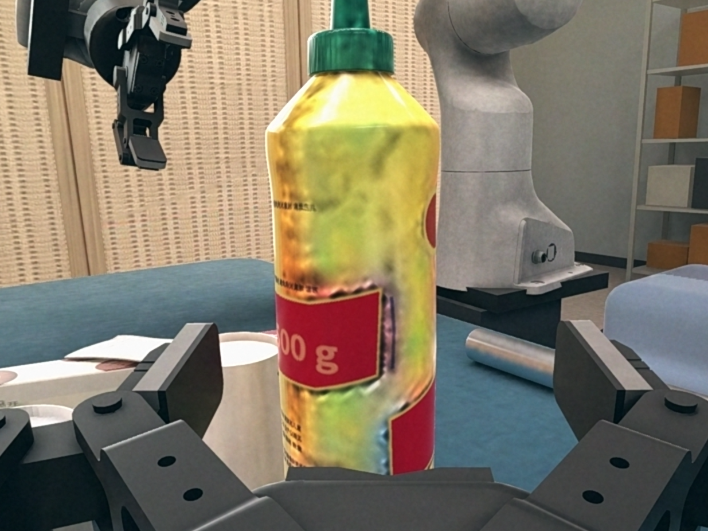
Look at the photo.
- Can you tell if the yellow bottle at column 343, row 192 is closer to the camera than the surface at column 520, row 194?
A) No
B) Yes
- B) Yes
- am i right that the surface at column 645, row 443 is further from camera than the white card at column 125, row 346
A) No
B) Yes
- A) No
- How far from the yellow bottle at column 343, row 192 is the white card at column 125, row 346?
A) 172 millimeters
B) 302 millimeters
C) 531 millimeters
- B) 302 millimeters
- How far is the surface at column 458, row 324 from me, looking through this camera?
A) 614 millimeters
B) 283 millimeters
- A) 614 millimeters
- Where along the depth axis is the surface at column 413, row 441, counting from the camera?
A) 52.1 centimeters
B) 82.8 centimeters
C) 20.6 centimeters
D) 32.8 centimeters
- C) 20.6 centimeters
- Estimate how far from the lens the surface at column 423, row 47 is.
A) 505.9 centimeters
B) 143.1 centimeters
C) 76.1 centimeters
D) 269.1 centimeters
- C) 76.1 centimeters
